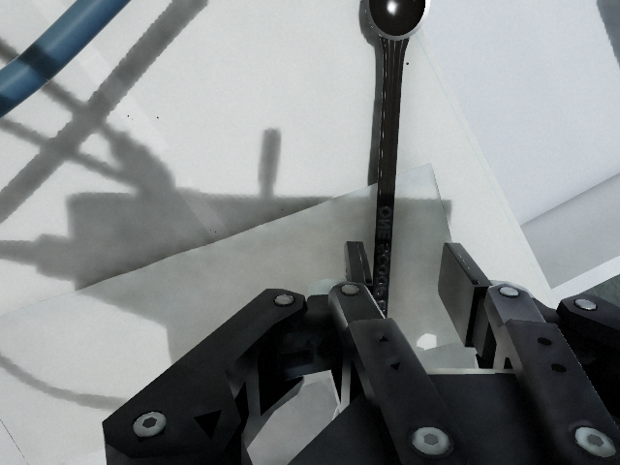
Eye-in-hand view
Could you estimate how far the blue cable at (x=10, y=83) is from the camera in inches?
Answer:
From the lens, the blue cable at (x=10, y=83) is about 4.5 inches away.
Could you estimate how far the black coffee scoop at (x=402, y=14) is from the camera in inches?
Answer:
From the lens, the black coffee scoop at (x=402, y=14) is about 6.0 inches away.
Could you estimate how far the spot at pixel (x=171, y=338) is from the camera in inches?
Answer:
From the lens, the spot at pixel (x=171, y=338) is about 8.0 inches away.
